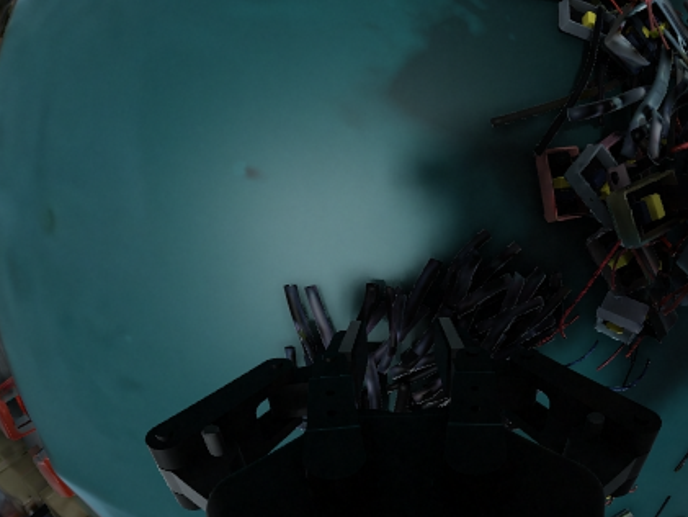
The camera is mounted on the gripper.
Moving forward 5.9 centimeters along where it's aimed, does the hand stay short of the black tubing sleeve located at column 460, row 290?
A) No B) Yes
A
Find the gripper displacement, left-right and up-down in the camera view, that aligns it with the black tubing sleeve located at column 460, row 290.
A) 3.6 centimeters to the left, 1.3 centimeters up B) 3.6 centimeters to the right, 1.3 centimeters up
B
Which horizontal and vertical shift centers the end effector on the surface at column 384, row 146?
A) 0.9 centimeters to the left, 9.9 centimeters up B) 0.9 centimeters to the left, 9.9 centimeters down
A
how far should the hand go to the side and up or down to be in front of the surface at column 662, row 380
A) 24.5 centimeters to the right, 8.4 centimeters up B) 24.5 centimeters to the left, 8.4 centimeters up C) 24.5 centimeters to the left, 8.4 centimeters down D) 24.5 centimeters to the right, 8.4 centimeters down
D
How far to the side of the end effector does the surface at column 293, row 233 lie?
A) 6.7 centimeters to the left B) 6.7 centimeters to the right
A
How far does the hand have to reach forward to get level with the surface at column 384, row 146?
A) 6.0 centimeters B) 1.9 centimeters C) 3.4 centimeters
A
